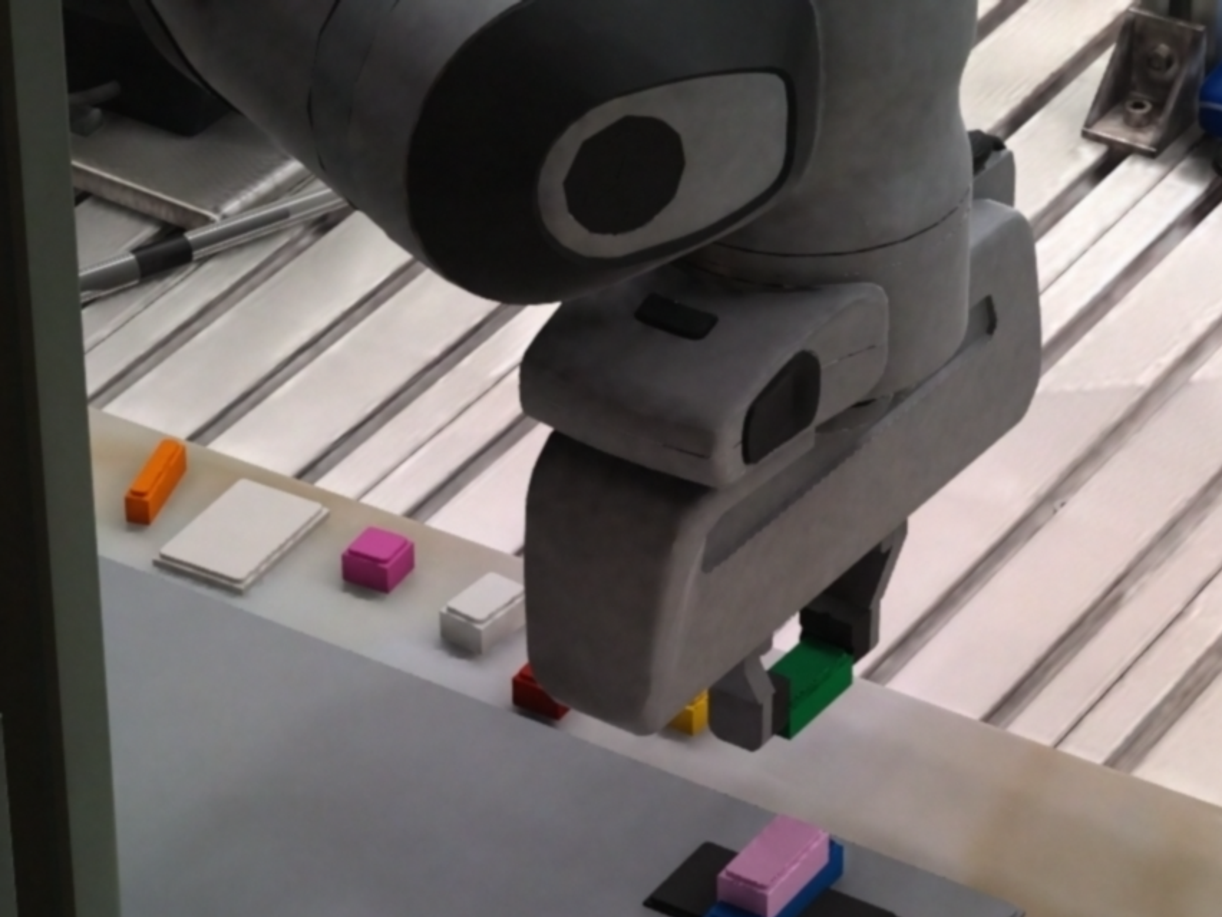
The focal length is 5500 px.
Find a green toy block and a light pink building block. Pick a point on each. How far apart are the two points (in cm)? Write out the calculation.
Green toy block: pixel (819, 669), depth ~ 151.1 cm
Light pink building block: pixel (776, 851), depth ~ 148.3 cm
Offset across the image ~ 5.0 cm
Depth offset = 151.1 - 148.3 = 2.8 cm
Distance = sqrt(offset across the image**2 + depth offset**2) = sqrt(5.0**2 + 2.8**2) = 5.7 cm
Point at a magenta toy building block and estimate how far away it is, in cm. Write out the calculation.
Pixel: (370, 556)
Edge pixels: (369, 588), (387, 531)
Size in the image = sqrt((387 - 369)**2 + (588 - 531)**2) = 60 px
Actual size ~ 1.8 cm
Distance from the camera = focal length * actual size / size in the image = 5500 * 1.8 / 60 = 165.0 cm
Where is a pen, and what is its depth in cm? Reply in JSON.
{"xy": [132, 263], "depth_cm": 176.2}
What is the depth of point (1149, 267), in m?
1.803
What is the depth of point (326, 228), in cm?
181.7
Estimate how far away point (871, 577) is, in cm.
151.9
